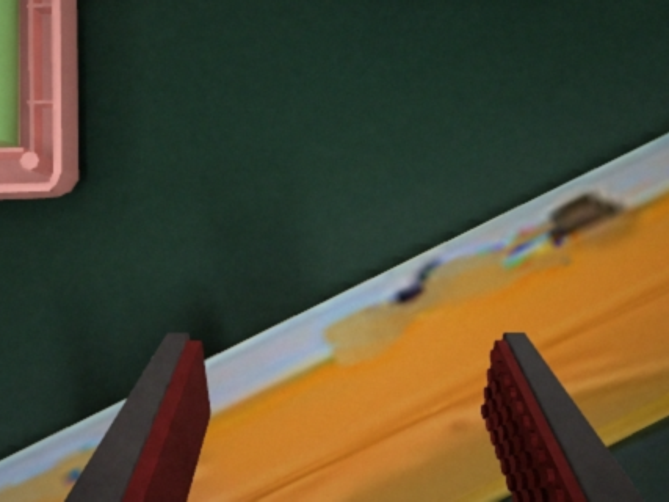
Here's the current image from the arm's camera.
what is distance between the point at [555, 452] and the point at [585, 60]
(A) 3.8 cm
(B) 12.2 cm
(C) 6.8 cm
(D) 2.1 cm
(B)
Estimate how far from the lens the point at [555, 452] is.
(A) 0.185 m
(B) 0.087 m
(B)
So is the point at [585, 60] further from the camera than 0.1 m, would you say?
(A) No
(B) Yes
(B)
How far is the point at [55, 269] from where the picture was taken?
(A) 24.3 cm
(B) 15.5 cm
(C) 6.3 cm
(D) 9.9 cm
(B)
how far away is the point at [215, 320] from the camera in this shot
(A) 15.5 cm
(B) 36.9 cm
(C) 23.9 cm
(A)
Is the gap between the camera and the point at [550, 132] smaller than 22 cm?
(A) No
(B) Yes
(B)
